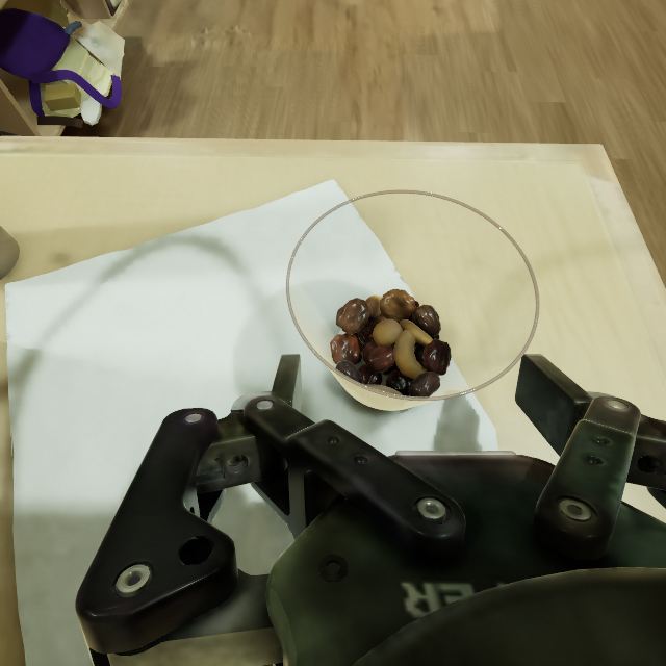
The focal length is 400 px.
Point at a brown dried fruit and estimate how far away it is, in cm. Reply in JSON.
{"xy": [356, 309], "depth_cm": 19.1}
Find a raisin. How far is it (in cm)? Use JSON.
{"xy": [426, 316], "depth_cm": 19.2}
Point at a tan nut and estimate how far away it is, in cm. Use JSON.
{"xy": [383, 334], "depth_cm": 18.5}
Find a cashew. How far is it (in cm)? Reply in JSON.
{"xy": [406, 339], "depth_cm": 18.4}
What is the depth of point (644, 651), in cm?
3.3
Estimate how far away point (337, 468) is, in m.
0.083
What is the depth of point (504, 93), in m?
1.576
